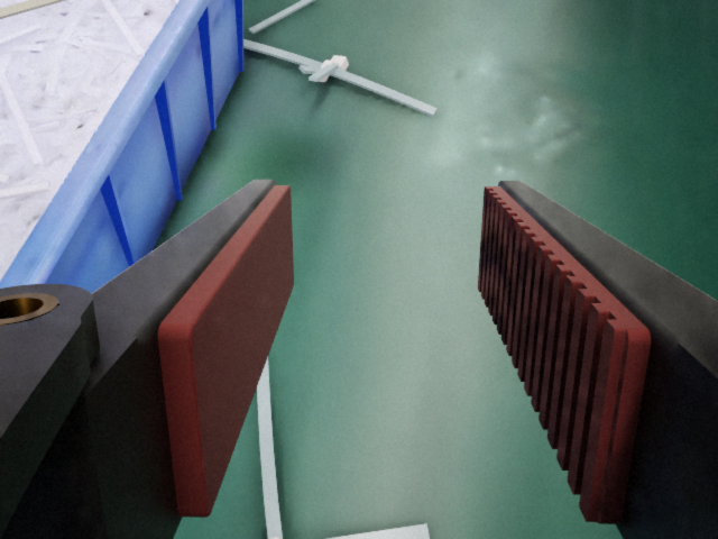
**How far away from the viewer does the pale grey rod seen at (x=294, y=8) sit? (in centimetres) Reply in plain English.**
The range from the camera to the pale grey rod seen at (x=294, y=8) is 36.7 cm.

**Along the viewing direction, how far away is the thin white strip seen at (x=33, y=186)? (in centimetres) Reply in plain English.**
The camera is separated from the thin white strip seen at (x=33, y=186) by 21.8 cm.

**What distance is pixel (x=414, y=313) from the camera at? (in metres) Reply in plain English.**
Pixel (x=414, y=313) sits 0.249 m from the camera.

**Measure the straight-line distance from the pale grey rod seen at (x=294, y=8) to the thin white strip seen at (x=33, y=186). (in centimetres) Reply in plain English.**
The pale grey rod seen at (x=294, y=8) and the thin white strip seen at (x=33, y=186) are 21.1 cm apart.

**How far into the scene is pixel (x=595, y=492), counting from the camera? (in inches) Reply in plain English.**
Measured from the camera, pixel (x=595, y=492) is 2.4 in away.

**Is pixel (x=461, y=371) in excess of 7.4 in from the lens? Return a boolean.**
True

